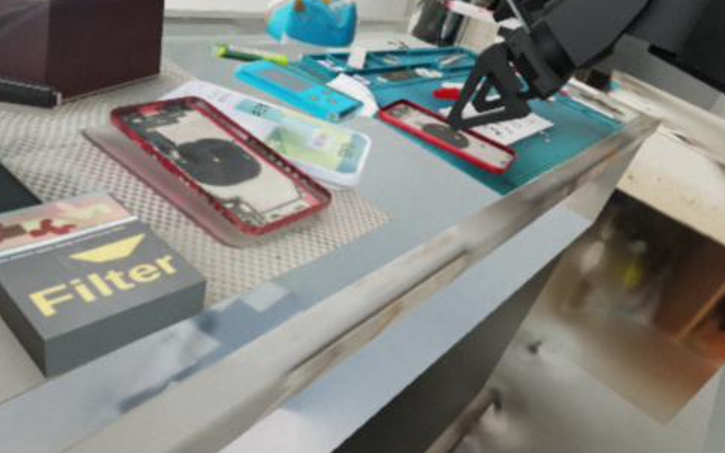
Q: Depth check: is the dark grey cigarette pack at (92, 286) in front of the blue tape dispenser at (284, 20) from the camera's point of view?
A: Yes
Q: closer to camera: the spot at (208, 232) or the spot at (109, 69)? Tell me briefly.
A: Pretty sure it's the spot at (208, 232).
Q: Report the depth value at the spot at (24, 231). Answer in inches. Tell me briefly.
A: About 10.0 inches from the camera.
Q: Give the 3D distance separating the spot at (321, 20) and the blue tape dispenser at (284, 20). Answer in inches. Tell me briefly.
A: I get 2.2 inches.
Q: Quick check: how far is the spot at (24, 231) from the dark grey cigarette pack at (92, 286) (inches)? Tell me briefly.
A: About 1.9 inches.
